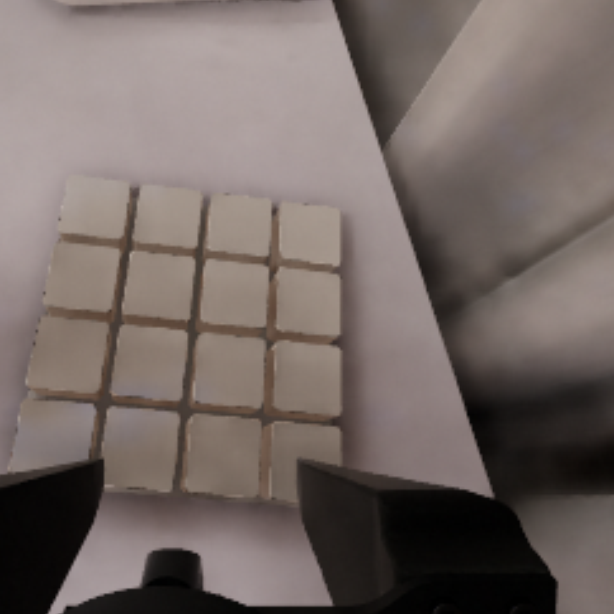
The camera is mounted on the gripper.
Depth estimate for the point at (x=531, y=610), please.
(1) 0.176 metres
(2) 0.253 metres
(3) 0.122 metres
(3) 0.122 metres
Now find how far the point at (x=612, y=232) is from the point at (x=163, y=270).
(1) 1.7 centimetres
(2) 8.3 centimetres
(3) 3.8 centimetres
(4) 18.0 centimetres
(4) 18.0 centimetres
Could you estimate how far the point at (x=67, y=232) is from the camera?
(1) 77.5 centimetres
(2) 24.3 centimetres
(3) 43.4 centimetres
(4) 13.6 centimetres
(2) 24.3 centimetres
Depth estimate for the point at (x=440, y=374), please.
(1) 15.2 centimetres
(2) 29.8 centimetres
(2) 29.8 centimetres
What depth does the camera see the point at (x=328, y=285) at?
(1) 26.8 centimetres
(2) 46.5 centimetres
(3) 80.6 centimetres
(1) 26.8 centimetres
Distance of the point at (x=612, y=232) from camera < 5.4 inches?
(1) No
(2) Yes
(1) No
